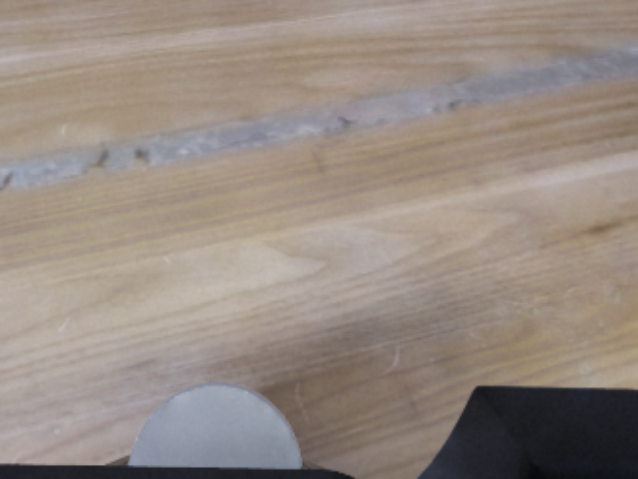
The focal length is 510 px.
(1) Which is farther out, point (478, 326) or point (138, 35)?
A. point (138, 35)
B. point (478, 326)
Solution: A. point (138, 35)
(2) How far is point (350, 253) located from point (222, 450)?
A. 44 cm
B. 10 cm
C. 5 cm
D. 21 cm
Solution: D. 21 cm
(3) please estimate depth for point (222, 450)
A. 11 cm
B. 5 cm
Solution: A. 11 cm
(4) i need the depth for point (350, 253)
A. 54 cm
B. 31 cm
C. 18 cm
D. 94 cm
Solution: B. 31 cm
